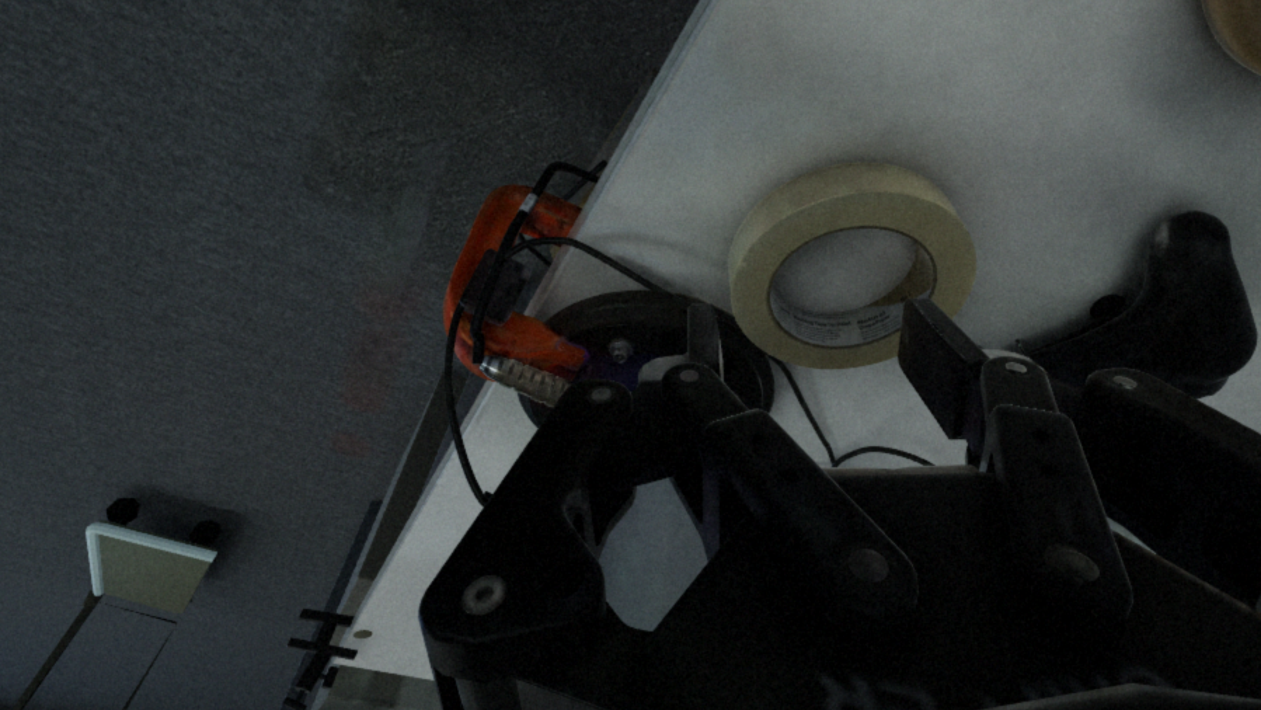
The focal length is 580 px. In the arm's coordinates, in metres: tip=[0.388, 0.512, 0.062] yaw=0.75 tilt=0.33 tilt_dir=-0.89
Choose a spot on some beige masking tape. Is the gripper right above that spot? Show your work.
Beige masking tape: at (946, 279)
Where the gripper would land: (763, 141)
Gap right in the image: about 0.088 m
Gap up in the image: about -0.063 m
Image right, in the arm's axes = (cos(yaw), sin(yaw)) = (cos(0.75), sin(0.75)) = (0.732, 0.682)
Image up, in the arm's axes = (-sin(yaw), cos(yaw)) = (-0.682, 0.732)
Move = gap right * image right + gap up * image up = 0.088 * (0.732, 0.682) + (-0.063) * (-0.682, 0.732) = (0.107, 0.014) m
Target = tip + move = (0.388, 0.512) + (0.107, 0.014) = (0.495, 0.526) m
Length of the move = sqrt(0.107^2 + 0.014^2) = 0.108 m
Lined up (within 0.02 m)? 0.108 >= 0.02, so no
